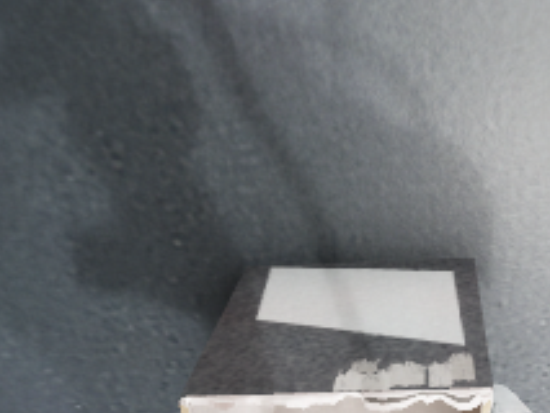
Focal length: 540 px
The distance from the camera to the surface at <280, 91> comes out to 0.130m.
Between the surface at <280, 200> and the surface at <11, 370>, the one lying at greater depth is the surface at <11, 370>.
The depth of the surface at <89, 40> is 0.136m.
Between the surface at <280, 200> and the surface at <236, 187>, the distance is 0.011m.
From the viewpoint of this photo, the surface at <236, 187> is 0.144m away.
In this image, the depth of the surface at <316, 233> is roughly 0.144m.
